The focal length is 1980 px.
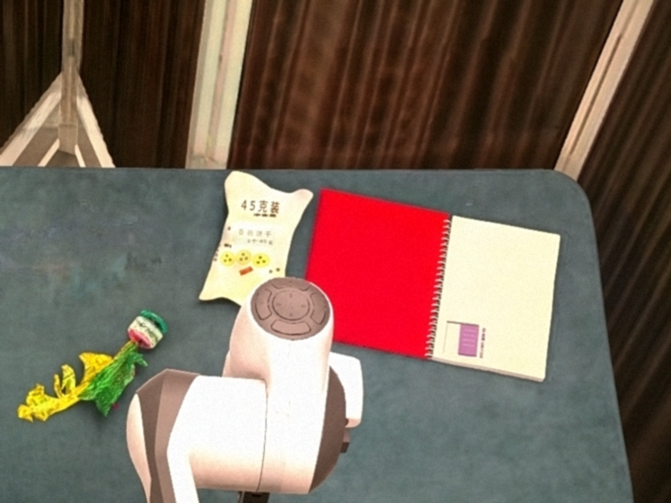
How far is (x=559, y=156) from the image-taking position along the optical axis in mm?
2694

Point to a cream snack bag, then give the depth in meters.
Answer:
(267, 235), 2.431 meters

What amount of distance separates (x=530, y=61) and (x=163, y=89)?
0.497m

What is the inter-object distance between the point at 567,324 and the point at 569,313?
15 mm

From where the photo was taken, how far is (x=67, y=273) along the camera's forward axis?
241.3 centimetres

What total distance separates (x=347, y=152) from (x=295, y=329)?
93.2cm

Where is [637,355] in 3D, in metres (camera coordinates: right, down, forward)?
(0.424, 0.146, 2.775)

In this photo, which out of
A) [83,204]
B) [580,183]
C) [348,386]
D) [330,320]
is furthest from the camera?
[580,183]

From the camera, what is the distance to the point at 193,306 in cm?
241.3

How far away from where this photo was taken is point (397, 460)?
2.346m

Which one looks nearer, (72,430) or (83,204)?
(72,430)

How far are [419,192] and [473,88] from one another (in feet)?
0.490

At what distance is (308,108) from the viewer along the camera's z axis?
248.0 centimetres

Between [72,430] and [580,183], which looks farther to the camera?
[580,183]

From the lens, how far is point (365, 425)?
236.3 cm

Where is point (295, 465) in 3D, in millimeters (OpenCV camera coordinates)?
(-33, 181, 1666)

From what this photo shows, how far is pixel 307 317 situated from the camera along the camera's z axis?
1678 millimetres

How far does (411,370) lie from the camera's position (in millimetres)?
2409
